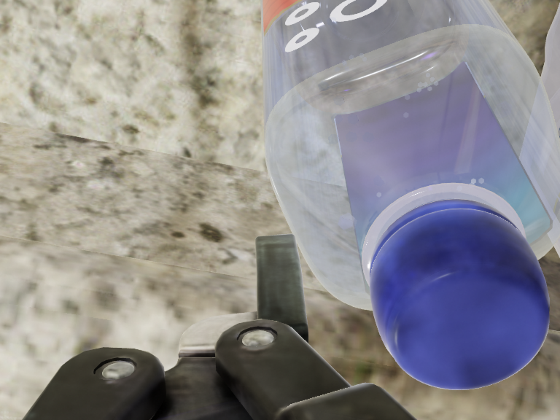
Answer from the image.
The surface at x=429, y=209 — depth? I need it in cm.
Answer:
The surface at x=429, y=209 sits about 16.1 cm away.
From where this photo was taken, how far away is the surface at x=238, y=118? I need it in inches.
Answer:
I'd say 13.0 in.
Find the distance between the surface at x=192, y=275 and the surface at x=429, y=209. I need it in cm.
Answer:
I get 10.8 cm.
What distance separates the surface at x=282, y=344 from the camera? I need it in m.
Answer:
Around 0.117 m.
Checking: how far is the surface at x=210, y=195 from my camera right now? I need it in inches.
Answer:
The depth is 12.5 in.
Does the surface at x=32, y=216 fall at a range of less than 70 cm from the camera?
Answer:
Yes.
